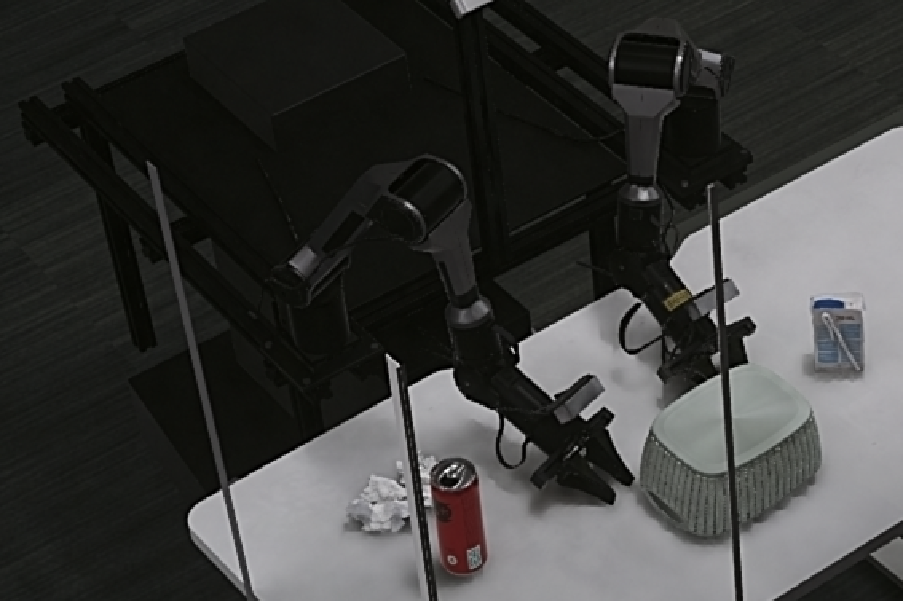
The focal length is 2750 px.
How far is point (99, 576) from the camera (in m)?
4.392
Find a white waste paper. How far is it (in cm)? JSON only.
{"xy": [374, 520], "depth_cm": 334.3}
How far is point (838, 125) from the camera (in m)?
5.129
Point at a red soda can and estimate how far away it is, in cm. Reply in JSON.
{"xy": [444, 475], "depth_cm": 321.2}
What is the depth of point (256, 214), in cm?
384.1
